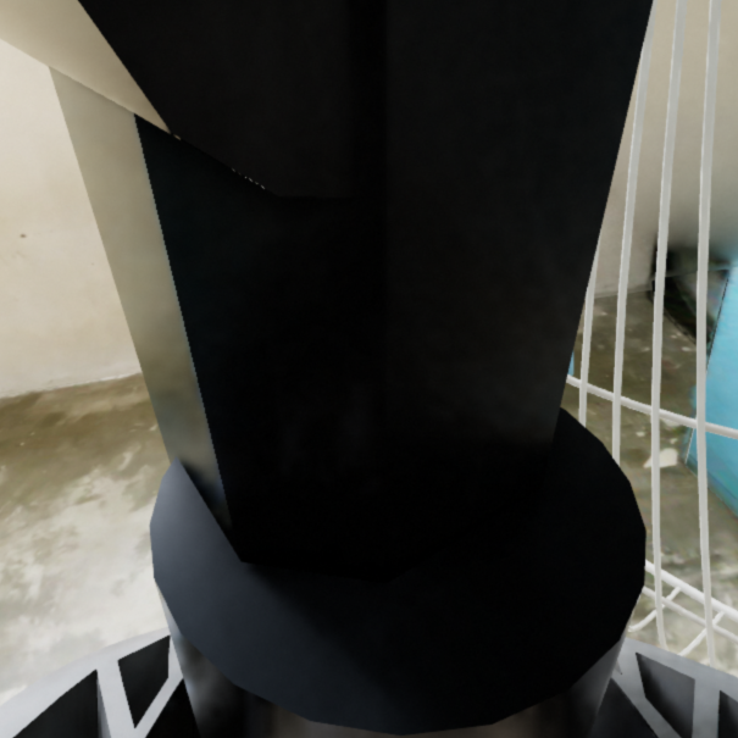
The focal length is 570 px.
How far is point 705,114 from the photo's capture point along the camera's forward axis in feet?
0.251

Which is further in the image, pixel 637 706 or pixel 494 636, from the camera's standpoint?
pixel 637 706

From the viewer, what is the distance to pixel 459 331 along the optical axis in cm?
3.3

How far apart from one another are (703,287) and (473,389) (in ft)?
0.218

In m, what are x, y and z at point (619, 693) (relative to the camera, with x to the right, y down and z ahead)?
(0.030, 0.039, 0.069)

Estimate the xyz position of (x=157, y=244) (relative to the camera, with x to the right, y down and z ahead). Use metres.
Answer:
(-0.011, -0.007, 0.030)

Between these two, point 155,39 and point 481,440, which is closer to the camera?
point 155,39

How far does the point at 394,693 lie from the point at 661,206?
79mm

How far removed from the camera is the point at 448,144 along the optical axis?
0.026 m

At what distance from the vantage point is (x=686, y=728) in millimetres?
74

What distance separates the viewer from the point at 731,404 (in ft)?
3.739

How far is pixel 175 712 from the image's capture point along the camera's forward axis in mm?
67

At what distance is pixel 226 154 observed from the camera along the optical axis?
21mm

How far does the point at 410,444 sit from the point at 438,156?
17 mm

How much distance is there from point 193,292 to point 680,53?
0.262 feet

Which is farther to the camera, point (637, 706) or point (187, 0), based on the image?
point (637, 706)

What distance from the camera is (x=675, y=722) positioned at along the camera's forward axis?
0.248 feet

